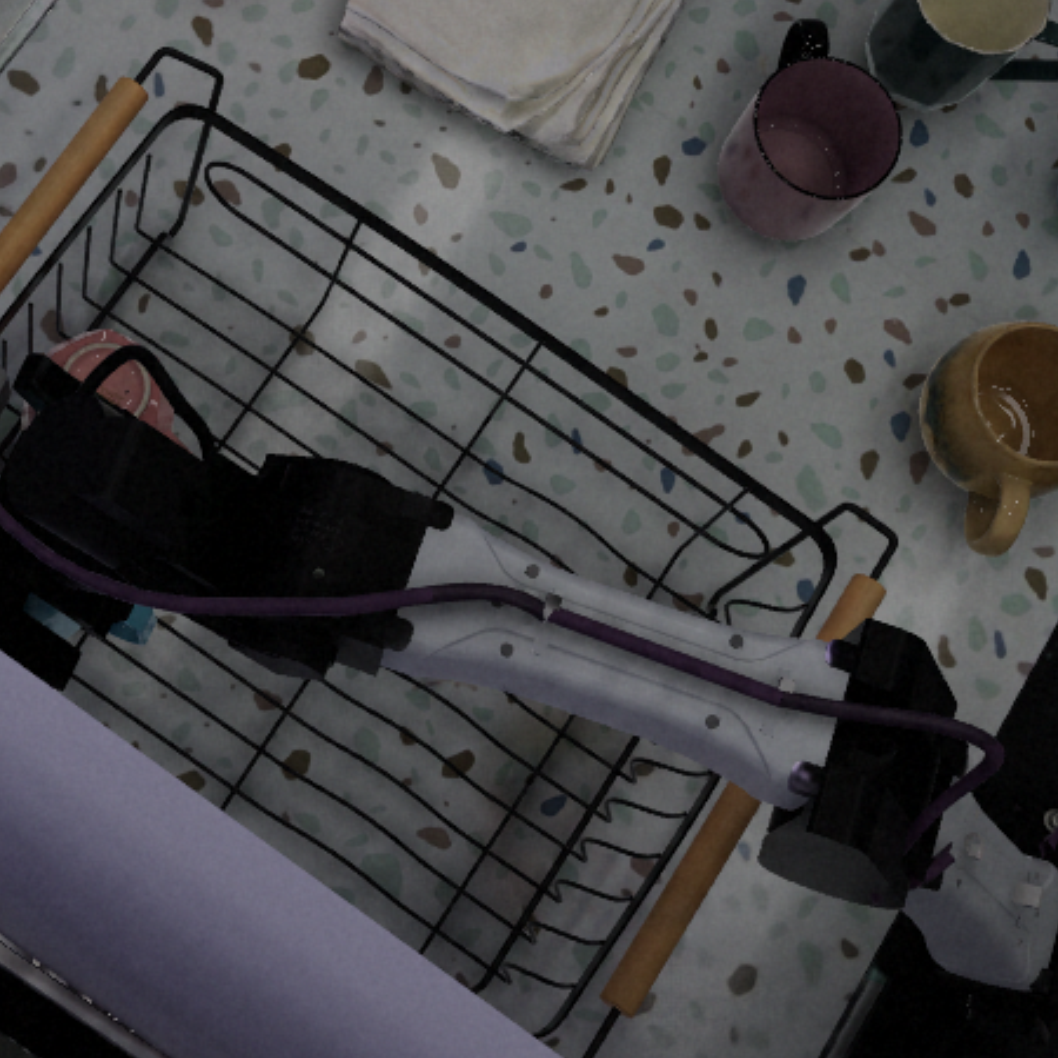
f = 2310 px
I want to know how far the tan brown cup near column 1026, row 436 is from the camera.
1) 2.56 m
2) 1.38 m
3) 8.82 m
4) 4.75 m
2
Is the purple cup near column 791, row 135 small enough across to fit a 0.2 m opening?
1) Yes
2) No
1
